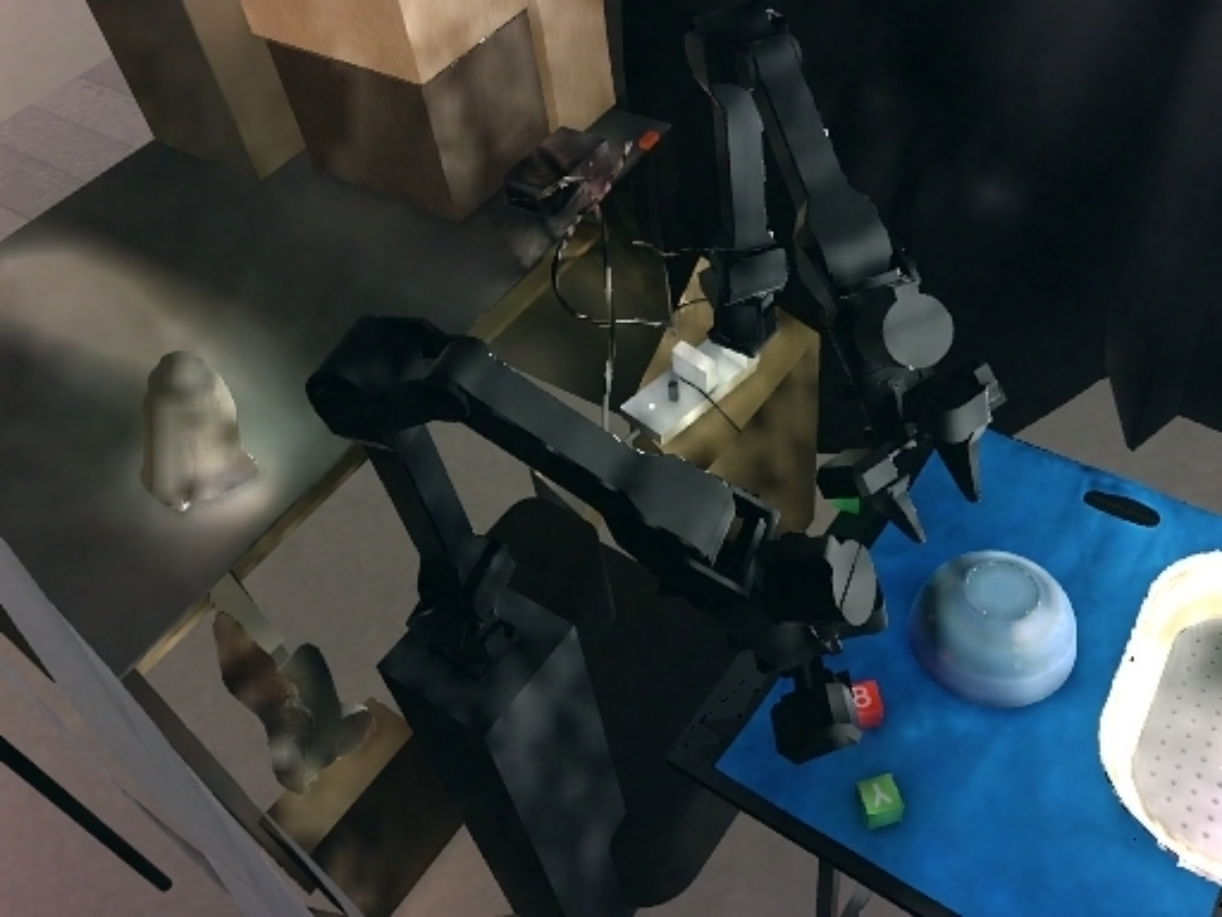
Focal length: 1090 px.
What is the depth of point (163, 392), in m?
1.184
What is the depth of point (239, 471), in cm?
123.6
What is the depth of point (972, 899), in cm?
84.8
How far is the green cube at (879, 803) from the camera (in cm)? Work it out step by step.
Real size ≈ 3.7 cm
Edge pixels: (872, 778), (885, 824)
Apparent size = √((885 − 872)² + (824 − 778)²) = 48 px
Distance = focal length × real size ÷ apparent size = 1090 × 3.7 ÷ 48 = 84.0 cm
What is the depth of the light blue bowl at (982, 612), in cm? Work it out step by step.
Real size ≈ 14.2 cm
Edge pixels: (906, 629), (1076, 629)
Apparent size = 1076 − 906 = 170 px
Distance = focal length × real size ÷ apparent size = 1090 × 14.2 ÷ 170 = 91.0 cm
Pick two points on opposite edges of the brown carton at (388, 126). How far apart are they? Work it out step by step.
Real size ≈ 36.5 cm
Edge pixels: (303, 137), (546, 108)
Apparent size = √((546 − 303)² + (137 − 108)²) = 245 px
